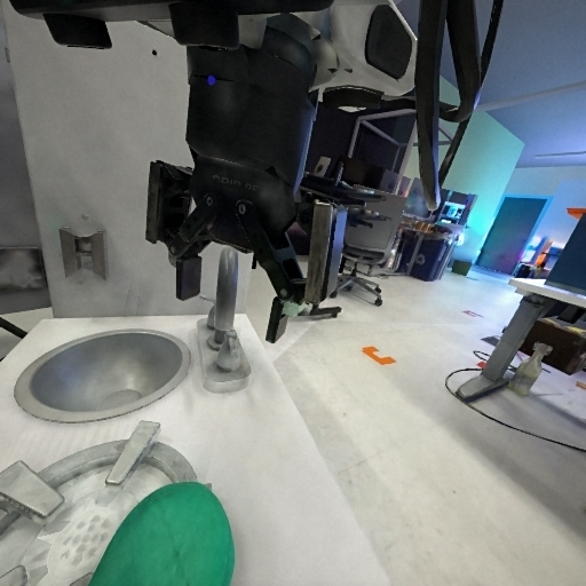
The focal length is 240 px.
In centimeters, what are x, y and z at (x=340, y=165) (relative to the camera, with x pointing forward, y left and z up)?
(126.3, -25.3, 67.9)

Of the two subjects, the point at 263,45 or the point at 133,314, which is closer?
the point at 263,45

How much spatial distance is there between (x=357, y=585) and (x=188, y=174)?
0.299 metres

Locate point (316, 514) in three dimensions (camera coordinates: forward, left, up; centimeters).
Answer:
(18.5, -1.8, -17.3)

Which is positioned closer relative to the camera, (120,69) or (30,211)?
(120,69)

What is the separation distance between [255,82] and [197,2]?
5.4cm

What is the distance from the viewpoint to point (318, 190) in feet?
4.243

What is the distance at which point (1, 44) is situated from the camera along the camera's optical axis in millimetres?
363

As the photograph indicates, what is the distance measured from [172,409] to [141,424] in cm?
5.0

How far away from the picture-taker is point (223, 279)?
228mm

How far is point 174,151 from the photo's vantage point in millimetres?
335

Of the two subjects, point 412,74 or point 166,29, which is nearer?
point 166,29

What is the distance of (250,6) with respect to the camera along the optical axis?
0.061m

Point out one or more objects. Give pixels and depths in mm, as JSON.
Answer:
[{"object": "tap spout", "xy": [226, 309], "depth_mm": 230}, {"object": "gray sink bowl", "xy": [127, 379], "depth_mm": 341}, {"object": "tap knob", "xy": [227, 363], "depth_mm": 286}, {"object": "translucent bottle", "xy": [527, 374], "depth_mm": 1185}]

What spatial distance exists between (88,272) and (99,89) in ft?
0.762

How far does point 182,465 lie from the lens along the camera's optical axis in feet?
0.621

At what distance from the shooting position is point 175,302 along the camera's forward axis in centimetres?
41.7

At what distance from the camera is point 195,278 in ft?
0.688
